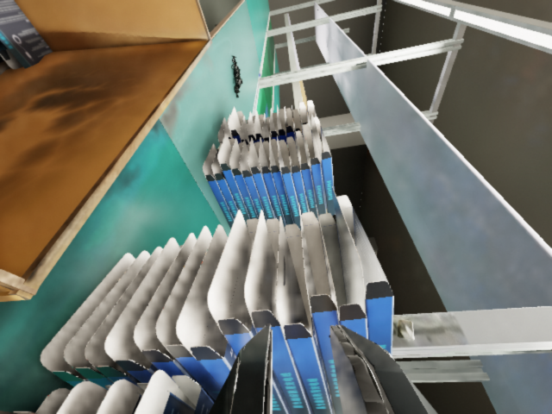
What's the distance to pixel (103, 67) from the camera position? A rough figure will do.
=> 15 inches.
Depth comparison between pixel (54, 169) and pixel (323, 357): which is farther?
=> Pixel (54, 169).
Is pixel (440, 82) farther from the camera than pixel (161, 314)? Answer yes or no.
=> Yes.
